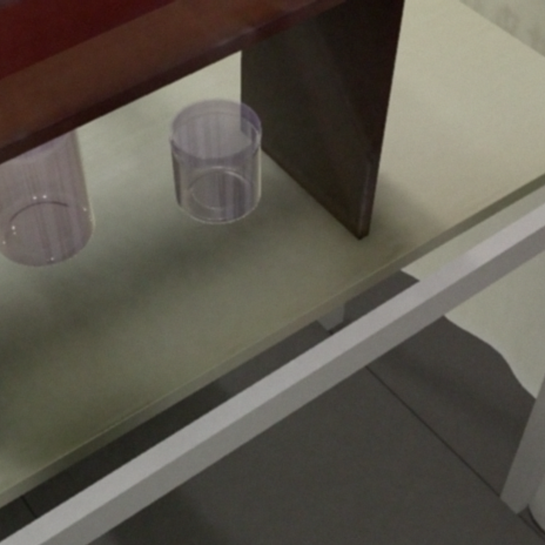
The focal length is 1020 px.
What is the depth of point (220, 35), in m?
0.653
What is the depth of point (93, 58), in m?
0.647
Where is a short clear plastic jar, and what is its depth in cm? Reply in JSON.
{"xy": [231, 169], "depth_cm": 88.4}
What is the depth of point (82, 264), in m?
0.916
